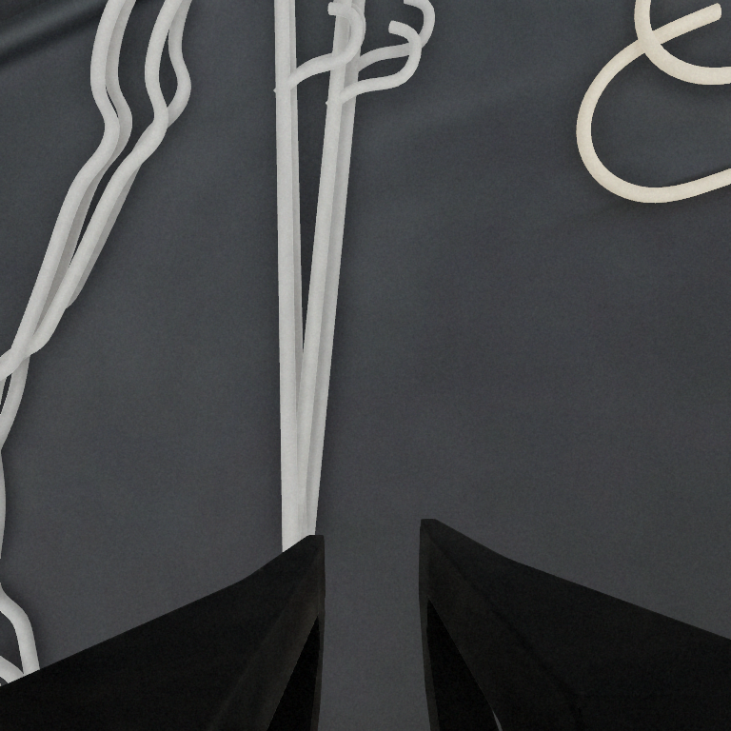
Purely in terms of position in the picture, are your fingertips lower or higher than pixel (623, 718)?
In the picture, the fingertips appear higher than pixel (623, 718).
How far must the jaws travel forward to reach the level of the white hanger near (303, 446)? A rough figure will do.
Around 9 cm forward.
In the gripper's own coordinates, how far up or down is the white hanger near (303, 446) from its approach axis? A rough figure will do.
Move 2 cm down.
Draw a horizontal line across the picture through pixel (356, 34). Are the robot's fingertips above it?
No.
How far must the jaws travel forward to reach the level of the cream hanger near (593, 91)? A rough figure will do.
Around 13 cm forward.
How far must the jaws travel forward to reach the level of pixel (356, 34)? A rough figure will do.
Around 14 cm forward.
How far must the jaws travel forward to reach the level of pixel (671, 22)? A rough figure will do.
Around 13 cm forward.
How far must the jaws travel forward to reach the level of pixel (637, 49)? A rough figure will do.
Around 13 cm forward.
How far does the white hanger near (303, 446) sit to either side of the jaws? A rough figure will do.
Just about 2 cm to the left.
